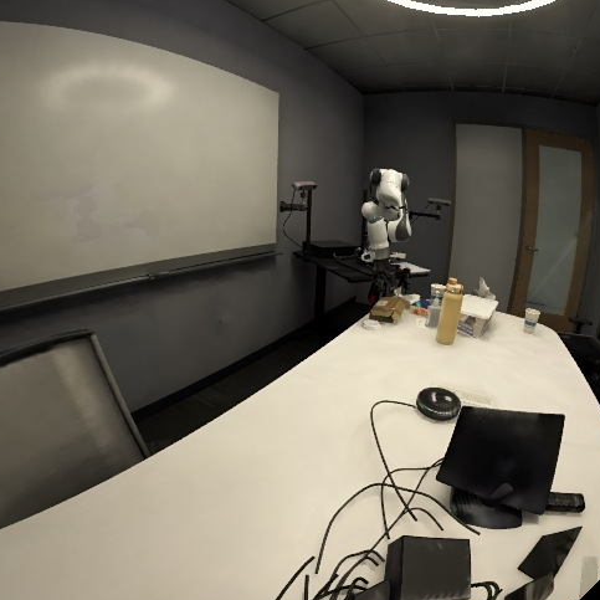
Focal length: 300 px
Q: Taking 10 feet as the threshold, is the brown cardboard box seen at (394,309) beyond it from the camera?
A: no
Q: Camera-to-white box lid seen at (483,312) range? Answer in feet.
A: around 4.2 feet
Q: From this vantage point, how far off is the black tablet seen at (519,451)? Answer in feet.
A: around 1.5 feet
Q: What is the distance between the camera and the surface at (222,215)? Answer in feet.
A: around 6.0 feet
